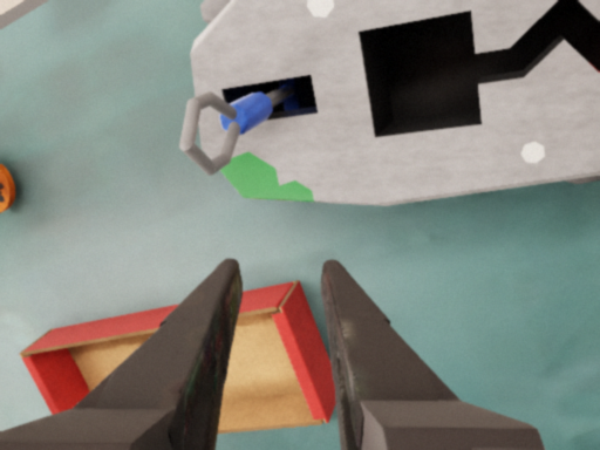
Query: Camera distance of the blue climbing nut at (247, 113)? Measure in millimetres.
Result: 194
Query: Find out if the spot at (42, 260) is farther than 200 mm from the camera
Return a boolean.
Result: true
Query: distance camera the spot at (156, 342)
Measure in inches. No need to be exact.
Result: 5
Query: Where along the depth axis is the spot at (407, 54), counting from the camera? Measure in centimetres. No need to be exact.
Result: 24
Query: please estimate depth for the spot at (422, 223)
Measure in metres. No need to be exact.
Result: 0.32
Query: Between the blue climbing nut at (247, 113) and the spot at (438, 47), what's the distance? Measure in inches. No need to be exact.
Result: 3
